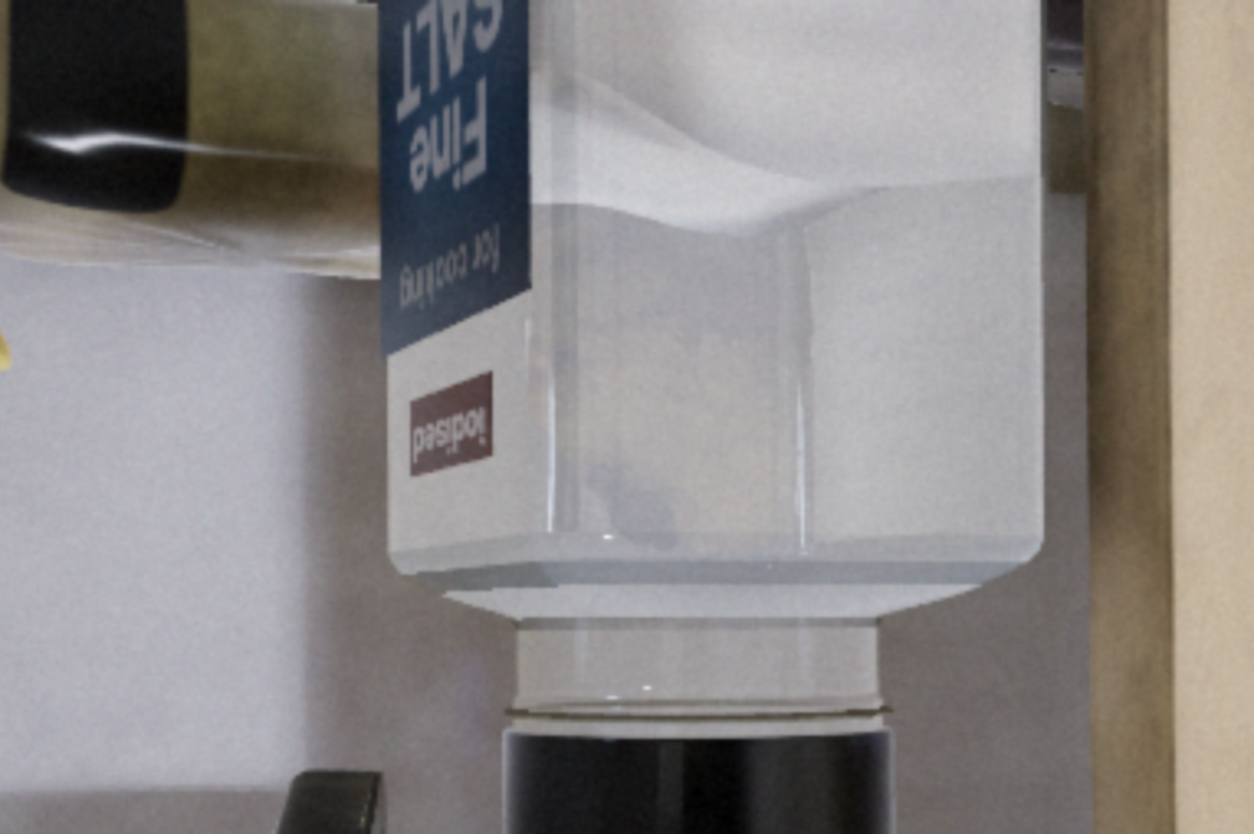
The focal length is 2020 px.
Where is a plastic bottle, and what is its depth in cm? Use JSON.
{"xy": [635, 428], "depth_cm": 24.5}
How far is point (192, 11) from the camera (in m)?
0.396
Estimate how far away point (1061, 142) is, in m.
0.513
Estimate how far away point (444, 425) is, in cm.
27.7
